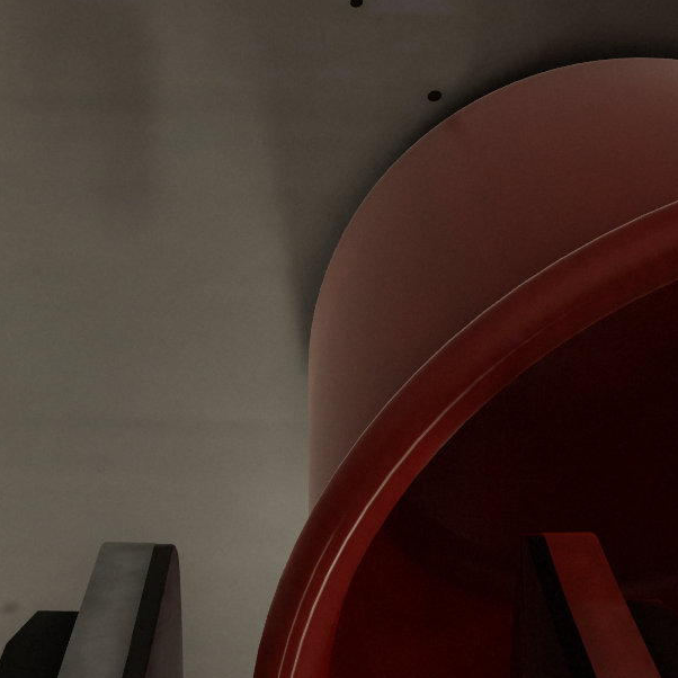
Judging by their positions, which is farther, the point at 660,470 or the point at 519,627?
the point at 660,470

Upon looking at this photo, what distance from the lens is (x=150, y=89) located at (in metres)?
0.15

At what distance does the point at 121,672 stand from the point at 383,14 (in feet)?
0.29

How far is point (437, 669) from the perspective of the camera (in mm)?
147

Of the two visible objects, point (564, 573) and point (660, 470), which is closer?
point (564, 573)

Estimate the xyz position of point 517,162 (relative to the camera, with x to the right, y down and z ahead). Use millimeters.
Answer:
(17, -17, 114)

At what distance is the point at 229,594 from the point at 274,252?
0.05m

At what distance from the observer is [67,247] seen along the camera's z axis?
0.513 feet

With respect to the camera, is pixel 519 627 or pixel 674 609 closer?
pixel 519 627

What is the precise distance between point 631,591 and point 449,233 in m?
0.09

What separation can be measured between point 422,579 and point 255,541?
0.083 ft

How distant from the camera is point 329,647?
0.292 feet

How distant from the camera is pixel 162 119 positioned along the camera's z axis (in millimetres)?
151

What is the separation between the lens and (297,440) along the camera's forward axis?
6.61 inches

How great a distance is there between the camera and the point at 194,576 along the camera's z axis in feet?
0.57

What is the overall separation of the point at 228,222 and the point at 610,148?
0.06 meters

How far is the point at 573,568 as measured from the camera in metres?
0.10

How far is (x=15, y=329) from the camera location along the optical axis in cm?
16.0

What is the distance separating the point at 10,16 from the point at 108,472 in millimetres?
64

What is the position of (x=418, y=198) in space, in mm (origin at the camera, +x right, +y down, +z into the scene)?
(8, -15, 127)

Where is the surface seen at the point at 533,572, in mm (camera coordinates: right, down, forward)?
(17, 20, 104)
